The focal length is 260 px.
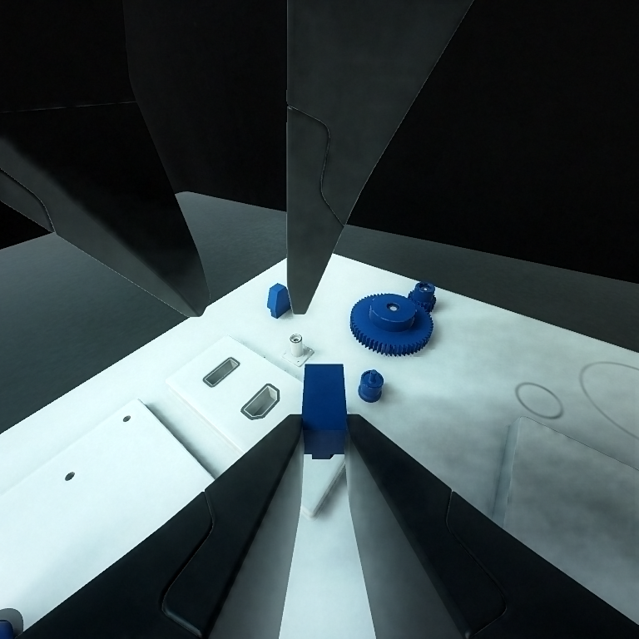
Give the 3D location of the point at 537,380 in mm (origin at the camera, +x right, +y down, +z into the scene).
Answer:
(141, 40, 165)

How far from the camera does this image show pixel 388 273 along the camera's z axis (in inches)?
10.32

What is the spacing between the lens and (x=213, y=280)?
10.58 inches

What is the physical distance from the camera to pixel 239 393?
15.2 centimetres

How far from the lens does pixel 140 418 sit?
141 millimetres

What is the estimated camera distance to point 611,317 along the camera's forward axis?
217 mm

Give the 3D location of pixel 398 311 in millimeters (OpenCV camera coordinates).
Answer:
(58, -6, 186)

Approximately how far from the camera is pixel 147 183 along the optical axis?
0.194 ft

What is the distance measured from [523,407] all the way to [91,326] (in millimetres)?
327

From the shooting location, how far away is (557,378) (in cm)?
16.6

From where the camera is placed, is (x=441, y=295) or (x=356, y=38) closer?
(x=356, y=38)

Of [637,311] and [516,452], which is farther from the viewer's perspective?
[637,311]

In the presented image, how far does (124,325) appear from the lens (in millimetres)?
219

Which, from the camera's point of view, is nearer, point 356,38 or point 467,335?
point 356,38

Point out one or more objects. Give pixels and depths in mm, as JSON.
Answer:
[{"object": "small blue block", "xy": [278, 299], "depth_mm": 201}, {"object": "small blue peg", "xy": [368, 378], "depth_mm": 153}]

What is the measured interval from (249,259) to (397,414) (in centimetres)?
23.6

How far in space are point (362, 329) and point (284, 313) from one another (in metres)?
0.070

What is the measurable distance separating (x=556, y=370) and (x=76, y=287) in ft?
1.396
